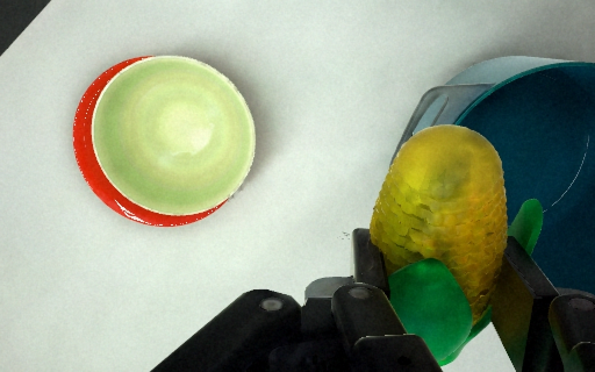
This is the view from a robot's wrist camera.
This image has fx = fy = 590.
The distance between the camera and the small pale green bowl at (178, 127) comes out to 327 mm.
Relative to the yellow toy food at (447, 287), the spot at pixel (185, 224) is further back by 213 mm.
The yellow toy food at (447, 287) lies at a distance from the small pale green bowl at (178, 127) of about 221 mm.
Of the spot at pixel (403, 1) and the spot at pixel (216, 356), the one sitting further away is the spot at pixel (403, 1).
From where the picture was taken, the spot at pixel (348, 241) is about 353 mm away.
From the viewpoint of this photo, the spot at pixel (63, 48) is 323 mm away.
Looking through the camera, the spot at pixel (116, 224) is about 353 mm away.
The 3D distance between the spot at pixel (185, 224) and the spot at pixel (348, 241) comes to 97 mm.
